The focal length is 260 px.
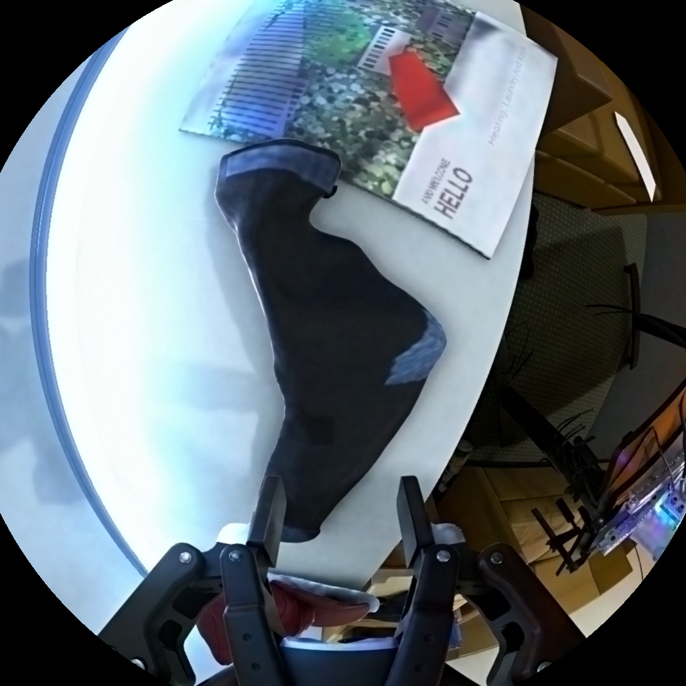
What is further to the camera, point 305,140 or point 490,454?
point 490,454

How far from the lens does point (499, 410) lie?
945 mm

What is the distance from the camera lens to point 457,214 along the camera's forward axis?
12.7 cm

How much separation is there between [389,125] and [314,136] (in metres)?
0.044

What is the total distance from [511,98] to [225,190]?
196 mm

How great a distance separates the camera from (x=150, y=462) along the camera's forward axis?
0.656 ft

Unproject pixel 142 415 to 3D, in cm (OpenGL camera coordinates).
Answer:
(-17.9, -6.5, -18.2)

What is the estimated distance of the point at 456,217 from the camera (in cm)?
12.7

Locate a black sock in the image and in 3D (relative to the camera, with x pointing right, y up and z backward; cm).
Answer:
(346, 419), at (0.2, -4.2, -14.2)

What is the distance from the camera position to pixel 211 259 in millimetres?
143

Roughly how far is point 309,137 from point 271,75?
0.063 m

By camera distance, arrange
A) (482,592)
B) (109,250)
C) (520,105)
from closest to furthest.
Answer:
(482,592) → (520,105) → (109,250)

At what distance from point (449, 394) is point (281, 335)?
115mm

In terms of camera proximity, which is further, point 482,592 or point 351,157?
point 351,157

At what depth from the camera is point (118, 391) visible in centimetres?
17.7

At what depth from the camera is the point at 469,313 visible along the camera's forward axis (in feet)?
0.479

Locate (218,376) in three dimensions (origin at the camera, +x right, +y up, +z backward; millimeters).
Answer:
(-85, -23, -165)

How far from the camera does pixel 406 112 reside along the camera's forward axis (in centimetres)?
11.0
